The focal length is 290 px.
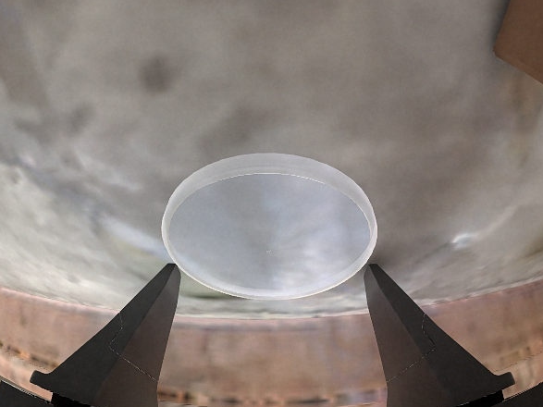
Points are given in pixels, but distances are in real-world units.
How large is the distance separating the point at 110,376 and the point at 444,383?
9.8 cm

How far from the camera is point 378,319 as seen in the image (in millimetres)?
108

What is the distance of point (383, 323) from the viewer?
10.3 cm

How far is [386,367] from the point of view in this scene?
0.099 m

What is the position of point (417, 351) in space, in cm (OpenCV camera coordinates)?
(4.7, 4.8, 7.7)

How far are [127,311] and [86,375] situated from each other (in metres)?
0.031

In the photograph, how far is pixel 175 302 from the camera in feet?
0.389

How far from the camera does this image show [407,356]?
83 mm

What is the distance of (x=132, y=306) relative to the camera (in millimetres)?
95

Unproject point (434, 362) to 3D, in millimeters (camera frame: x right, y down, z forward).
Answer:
(49, 49, 70)

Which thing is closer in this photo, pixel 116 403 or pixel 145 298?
pixel 116 403

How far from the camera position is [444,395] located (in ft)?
0.197

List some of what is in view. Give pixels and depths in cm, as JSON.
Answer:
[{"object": "clear lid", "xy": [252, 207], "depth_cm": 9.1}]

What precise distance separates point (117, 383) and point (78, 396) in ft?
0.052

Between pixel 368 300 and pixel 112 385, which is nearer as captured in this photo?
pixel 112 385

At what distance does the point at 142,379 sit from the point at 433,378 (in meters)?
0.099

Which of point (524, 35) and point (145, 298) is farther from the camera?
point (145, 298)

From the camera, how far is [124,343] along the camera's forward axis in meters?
0.078
